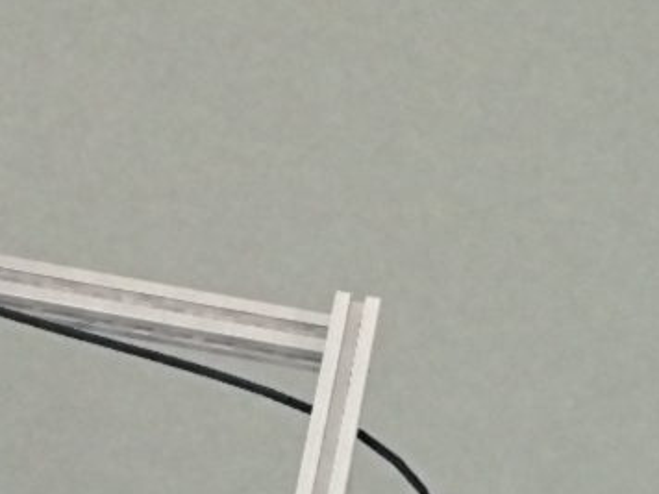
distance camera the surface at (326, 382)
(Unit: millimetres) 857
What distance is there between the surface at (232, 341) and the surface at (23, 285) (millimetres)? 96
What's the z-distance of the surface at (193, 321) from the camera (millimetres)? 892
Find the distance between the surface at (232, 341) and the camera. (Unit: millimetres) 893
how far between the surface at (193, 321) and the surface at (154, 324)
(Unit: millimetres) 17
How far is the surface at (271, 330) from where the picture was taken (millimetres)? 892
What depth does the camera see the surface at (171, 287) at (millimetres)? 900
